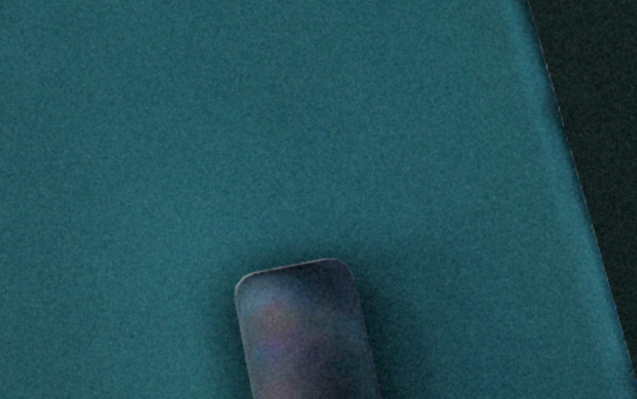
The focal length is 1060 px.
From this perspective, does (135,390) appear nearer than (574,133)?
Yes

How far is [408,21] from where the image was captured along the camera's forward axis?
0.491 ft

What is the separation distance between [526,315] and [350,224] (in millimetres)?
25

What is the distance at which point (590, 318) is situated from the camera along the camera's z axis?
0.137 metres

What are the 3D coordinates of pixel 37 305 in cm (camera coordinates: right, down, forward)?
(-3.6, 1.4, 13.5)

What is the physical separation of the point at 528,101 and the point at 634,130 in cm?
2.4

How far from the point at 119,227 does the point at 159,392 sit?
23mm

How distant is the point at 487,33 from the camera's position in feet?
0.490

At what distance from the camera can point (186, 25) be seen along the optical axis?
0.487ft

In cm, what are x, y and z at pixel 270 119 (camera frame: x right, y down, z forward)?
(-0.6, -1.1, 14.4)

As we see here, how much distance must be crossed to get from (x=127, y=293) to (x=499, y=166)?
0.052 meters

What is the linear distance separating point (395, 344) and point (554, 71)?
0.055 m

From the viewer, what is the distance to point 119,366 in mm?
133

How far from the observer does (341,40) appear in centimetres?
14.8

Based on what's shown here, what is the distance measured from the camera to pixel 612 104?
162 mm

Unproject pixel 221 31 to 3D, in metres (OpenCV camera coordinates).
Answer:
(-0.014, -0.024, 0.148)

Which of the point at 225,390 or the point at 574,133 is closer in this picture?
the point at 225,390

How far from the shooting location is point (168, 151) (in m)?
0.142

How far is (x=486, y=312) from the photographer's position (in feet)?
0.448
